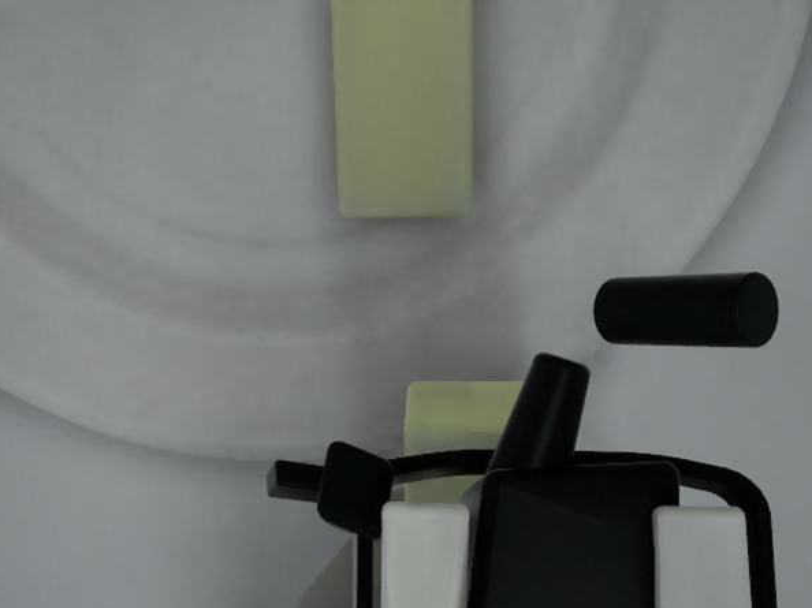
<question>What is the depth value of the pale yellow block at pixel (414, 149)?</question>
<answer>148 mm</answer>
<question>With a tolerance of 50 mm, is the gripper pointed at the pale yellow block at pixel (414, 149)?</question>
<answer>yes</answer>
